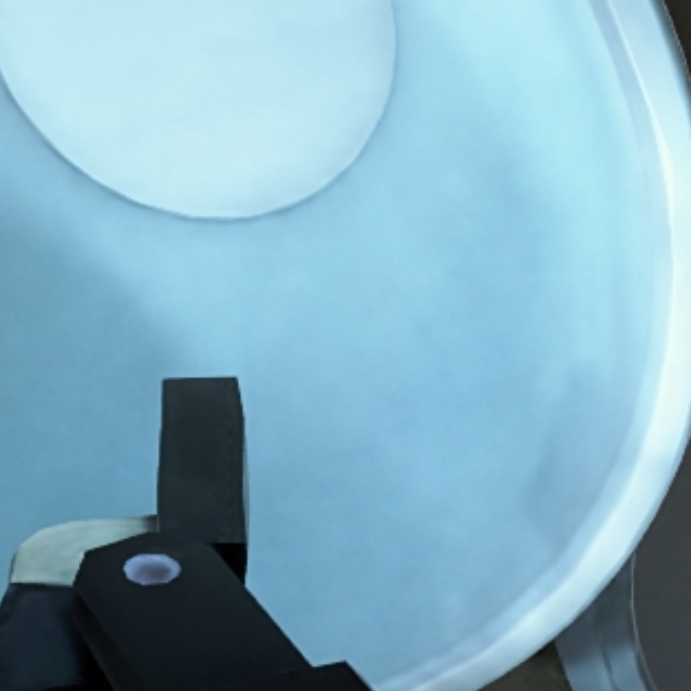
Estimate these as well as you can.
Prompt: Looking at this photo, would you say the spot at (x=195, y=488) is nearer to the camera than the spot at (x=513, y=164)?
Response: yep

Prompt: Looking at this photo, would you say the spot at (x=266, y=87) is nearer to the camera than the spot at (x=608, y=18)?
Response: nope

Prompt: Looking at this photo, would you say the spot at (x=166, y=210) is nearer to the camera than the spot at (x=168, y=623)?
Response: nope

